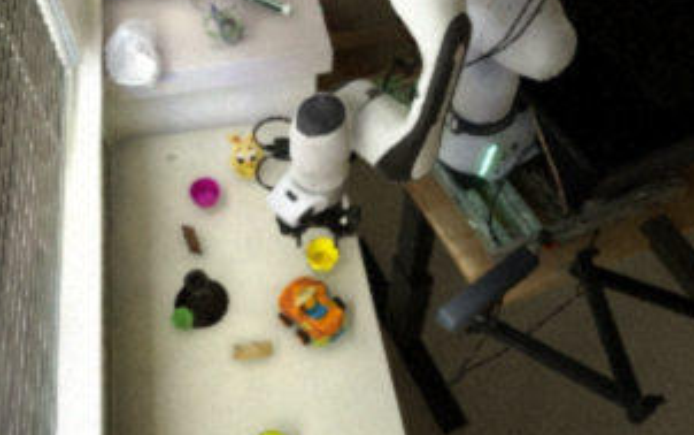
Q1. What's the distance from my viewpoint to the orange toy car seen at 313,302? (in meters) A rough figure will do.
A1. 1.2 m

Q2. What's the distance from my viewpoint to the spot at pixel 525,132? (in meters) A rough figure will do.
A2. 1.4 m

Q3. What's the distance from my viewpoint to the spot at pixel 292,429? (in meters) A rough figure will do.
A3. 1.2 m

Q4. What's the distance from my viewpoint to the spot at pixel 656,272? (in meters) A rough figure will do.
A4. 2.3 m

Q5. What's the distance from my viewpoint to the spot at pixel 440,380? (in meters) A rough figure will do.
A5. 2.1 m

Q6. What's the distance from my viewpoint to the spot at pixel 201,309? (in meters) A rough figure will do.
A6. 1.2 m

